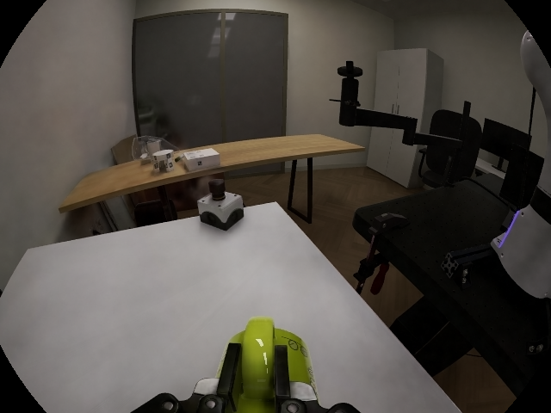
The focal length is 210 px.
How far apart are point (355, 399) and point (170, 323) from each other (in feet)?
0.87

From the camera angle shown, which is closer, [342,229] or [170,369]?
[170,369]

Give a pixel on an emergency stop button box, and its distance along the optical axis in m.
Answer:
[210, 206], 0.444 m

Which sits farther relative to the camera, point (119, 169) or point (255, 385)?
point (119, 169)

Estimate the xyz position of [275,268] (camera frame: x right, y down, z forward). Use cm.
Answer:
(0.1, 11.0, 36.3)

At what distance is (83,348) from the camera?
0.17m

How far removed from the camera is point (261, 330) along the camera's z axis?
0.11 meters

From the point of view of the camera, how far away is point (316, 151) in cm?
127.2

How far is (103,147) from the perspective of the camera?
1.23 metres

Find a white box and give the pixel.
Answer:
[199,160]

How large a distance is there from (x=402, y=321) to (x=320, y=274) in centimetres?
45.2

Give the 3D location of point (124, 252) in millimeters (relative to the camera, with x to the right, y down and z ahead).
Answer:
(-325, 99, 369)

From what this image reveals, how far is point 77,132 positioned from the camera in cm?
86.2

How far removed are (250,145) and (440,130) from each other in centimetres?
150.7

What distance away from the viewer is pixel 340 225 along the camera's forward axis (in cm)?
176.5

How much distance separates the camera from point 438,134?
4.245 ft

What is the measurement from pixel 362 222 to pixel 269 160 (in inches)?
30.91

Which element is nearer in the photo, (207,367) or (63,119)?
(207,367)

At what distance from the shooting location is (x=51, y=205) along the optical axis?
2.071ft
